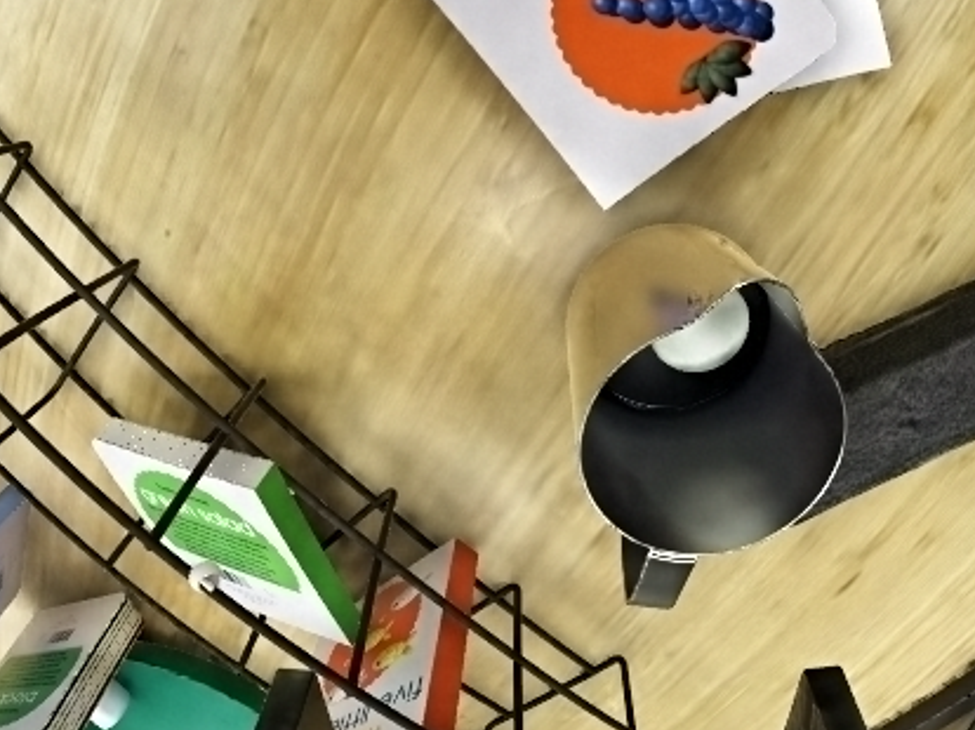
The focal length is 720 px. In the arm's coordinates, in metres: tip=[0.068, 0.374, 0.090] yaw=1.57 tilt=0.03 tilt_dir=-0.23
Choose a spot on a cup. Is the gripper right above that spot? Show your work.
Cup: at (660, 488)
Where the gripper would land: (559, 360)
Error right in the image ~ 0.031 m
Error up in the image ~ -0.018 m
Image right, in the arm's axes = (cos(yaw), sin(yaw)) = (cos(1.57), sin(1.57)) = (0.001, 1.000)
Image up, in the arm's axes = (-sin(yaw), cos(yaw)) = (-1.000, 0.001)
Move = error right * image right + error up * image up = 0.031 * (0.001, 1.000) + (-0.018) * (-1.000, 0.001) = (0.018, 0.031) m
Goal = tip + move = (0.068, 0.374) + (0.018, 0.031) = (0.086, 0.405) m
Length of the move = sqrt(0.018**2 + 0.031**2) = 0.036 m
Lined up (within 0.02 m)? 0.036 >= 0.02, so no
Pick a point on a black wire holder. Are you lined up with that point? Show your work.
Black wire holder: at (208, 568)
Where the gripper would land: (559, 360)
Error right in the image ~ -0.088 m
Error up in the image ~ -0.007 m
Image right, in the arm's axes = (cos(yaw), sin(yaw)) = (cos(1.57), sin(1.57)) = (0.001, 1.000)
Image up, in the arm's axes = (-sin(yaw), cos(yaw)) = (-1.000, 0.001)
Move = error right * image right + error up * image up = -0.088 * (0.001, 1.000) + (-0.007) * (-1.000, 0.001) = (0.007, -0.088) m
Goal = tip + move = (0.068, 0.374) + (0.007, -0.088) = (0.075, 0.286) m
Length of the move = sqrt(0.007**2 + (-0.088)**2) = 0.088 m
Lined up (within 0.02 m)? 0.088 >= 0.02, so no
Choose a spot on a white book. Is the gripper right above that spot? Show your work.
White book: at (611, 43)
Where the gripper would land: (559, 360)
Error right in the image ~ 0.014 m
Error up in the image ~ 0.110 m
Image right, in the arm's axes = (cos(yaw), sin(yaw)) = (cos(1.57), sin(1.57)) = (0.001, 1.000)
Image up, in the arm's axes = (-sin(yaw), cos(yaw)) = (-1.000, 0.001)
Move = error right * image right + error up * image up = 0.014 * (0.001, 1.000) + 0.110 * (-1.000, 0.001) = (-0.110, 0.014) m
Goal = tip + move = (0.068, 0.374) + (-0.110, 0.014) = (-0.042, 0.388) m
Length of the move = sqrt((-0.110)**2 + 0.014**2) = 0.111 m
Lined up (within 0.02 m)? 0.111 >= 0.02, so no
